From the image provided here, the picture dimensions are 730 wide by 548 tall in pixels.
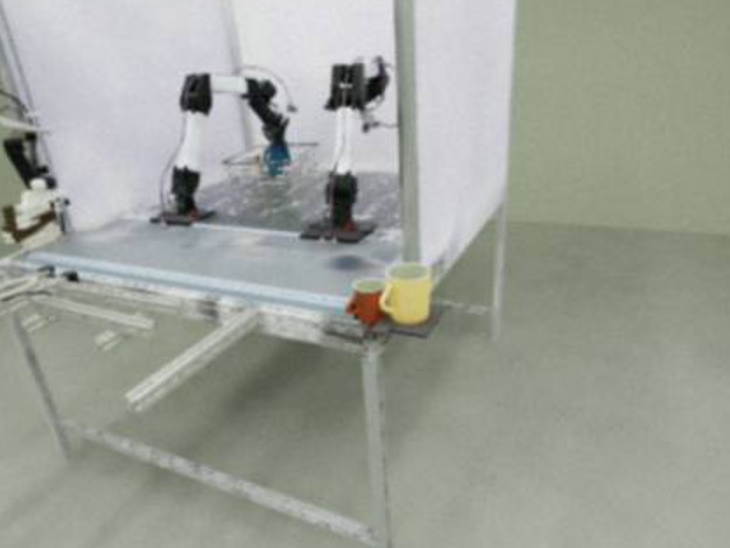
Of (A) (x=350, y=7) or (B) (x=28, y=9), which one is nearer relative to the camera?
(B) (x=28, y=9)

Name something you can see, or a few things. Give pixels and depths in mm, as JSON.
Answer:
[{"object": "orange-red mug", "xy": [365, 309], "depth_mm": 972}, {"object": "yellow mug", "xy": [403, 282], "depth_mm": 920}]

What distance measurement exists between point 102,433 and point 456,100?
1.500 metres

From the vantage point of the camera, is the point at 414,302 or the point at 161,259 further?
the point at 161,259

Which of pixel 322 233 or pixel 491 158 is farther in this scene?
pixel 491 158

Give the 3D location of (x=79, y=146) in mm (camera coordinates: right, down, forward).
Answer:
(-966, -433, 1708)

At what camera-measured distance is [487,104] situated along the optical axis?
1594 mm

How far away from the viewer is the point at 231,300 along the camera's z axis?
1.135 meters

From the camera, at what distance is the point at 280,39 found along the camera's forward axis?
7.324ft

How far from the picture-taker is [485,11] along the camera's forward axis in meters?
1.447

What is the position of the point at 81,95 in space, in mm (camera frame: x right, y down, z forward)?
(-950, -598, 1695)

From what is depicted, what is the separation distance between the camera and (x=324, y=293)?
110.7cm

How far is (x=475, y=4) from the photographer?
1.345 m

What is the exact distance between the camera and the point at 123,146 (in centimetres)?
186.1

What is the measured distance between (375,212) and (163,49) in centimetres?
110.7

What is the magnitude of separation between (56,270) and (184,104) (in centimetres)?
68.7

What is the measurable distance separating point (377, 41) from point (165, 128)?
91.9cm

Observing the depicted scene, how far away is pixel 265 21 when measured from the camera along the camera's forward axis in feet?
7.325
